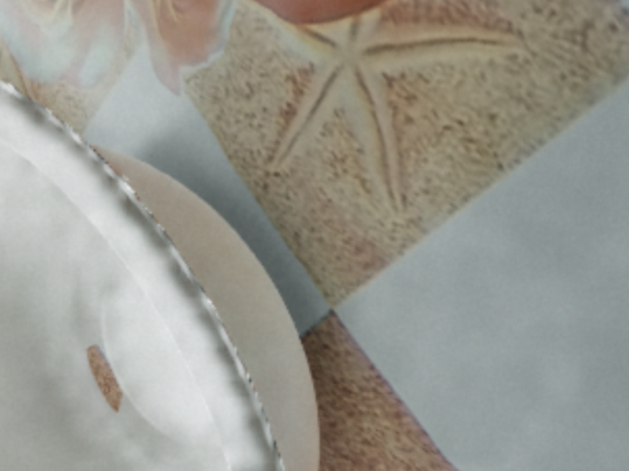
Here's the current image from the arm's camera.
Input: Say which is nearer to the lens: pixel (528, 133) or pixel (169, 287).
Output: pixel (169, 287)
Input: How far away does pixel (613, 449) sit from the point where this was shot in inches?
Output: 4.8 inches
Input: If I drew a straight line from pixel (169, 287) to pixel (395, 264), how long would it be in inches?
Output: 1.9 inches
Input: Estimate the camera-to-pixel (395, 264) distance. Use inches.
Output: 5.2 inches
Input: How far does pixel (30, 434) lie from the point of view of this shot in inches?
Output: 7.6 inches
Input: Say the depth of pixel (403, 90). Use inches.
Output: 5.0 inches
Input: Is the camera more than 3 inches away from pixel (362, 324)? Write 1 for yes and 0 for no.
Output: 1
